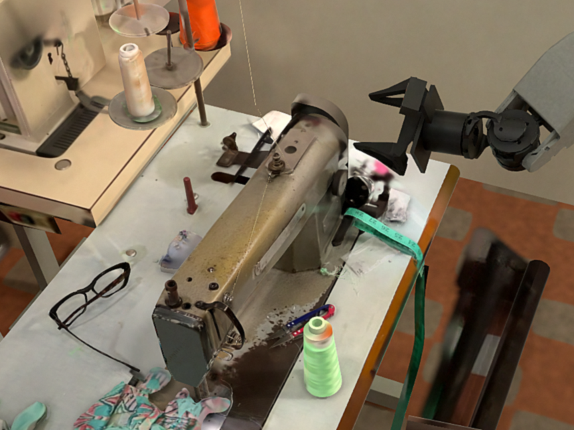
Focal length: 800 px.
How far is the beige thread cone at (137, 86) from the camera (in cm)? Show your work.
True size ≈ 11.6 cm
Edges: (128, 43), (143, 116)
Size in the image = √((143 − 128)² + (116 − 43)²) = 75 px
Depth = focal length × true size ÷ size in the image = 800 × 11.6 ÷ 75 = 123.7 cm
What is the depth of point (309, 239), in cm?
124.6
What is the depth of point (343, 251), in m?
1.330
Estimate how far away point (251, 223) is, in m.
1.066
